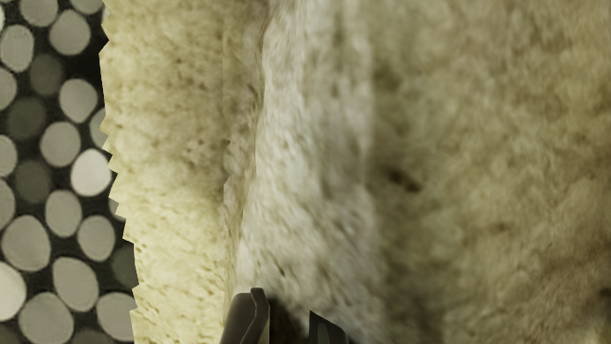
Operator: How far away does point (302, 224) sit from the point where this was shot?
Robot: roughly 0.110 meters
Operator: is the camera less than 0.08 meters away from point (575, 141)
Answer yes or no.
Robot: no
Operator: Would you say point (296, 116) or point (205, 153) is farther from the camera?
Robot: point (205, 153)
Operator: Point (601, 335) and point (575, 141): distance?
Robot: roughly 0.044 meters
Operator: How big is the depth gap between point (205, 136) and point (601, 335)?
Robot: roughly 0.037 meters
Operator: What's the straight distance from point (302, 224) over to point (263, 240)?
Robot: roughly 0.020 meters
Operator: How far is point (205, 136) from point (205, 153)?
Robot: roughly 0.004 meters
